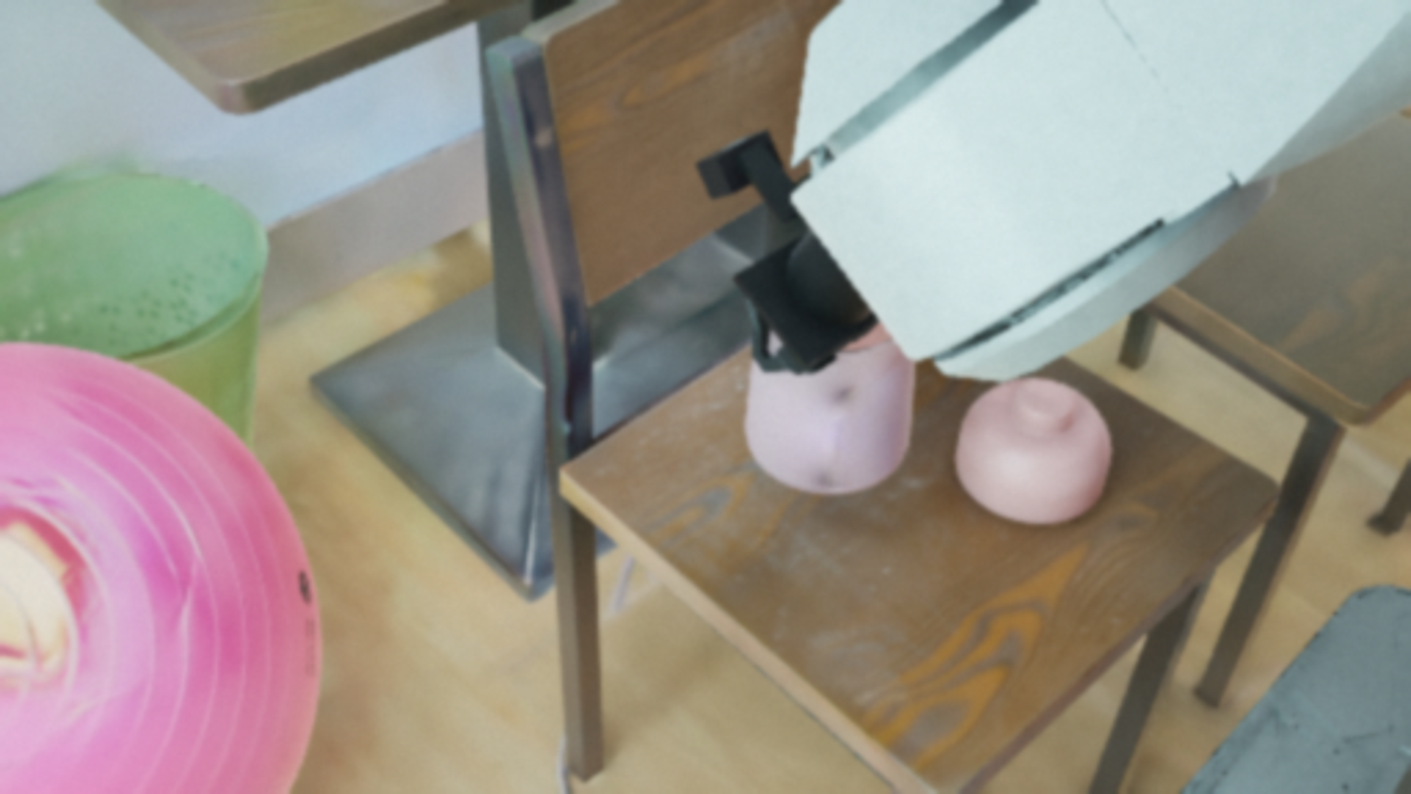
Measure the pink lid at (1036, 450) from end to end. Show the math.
Physical size: about 10.4 cm
Endpoints: (962, 432), (1107, 468)
Size in pixels = sqrt((1107 - 962)^2 + (468 - 432)^2) = 149 px
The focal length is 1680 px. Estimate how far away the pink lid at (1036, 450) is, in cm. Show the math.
Depth = focal length * physical size / size in pixels = 1680 * 10.4 / 149 = 117.3 cm
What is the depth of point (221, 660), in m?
1.207
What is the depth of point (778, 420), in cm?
106.8
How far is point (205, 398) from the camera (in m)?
1.572
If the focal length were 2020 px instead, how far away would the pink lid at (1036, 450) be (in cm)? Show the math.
Depth = focal length * physical size / size in pixels = 2020 * 10.4 / 149 = 141.0 cm
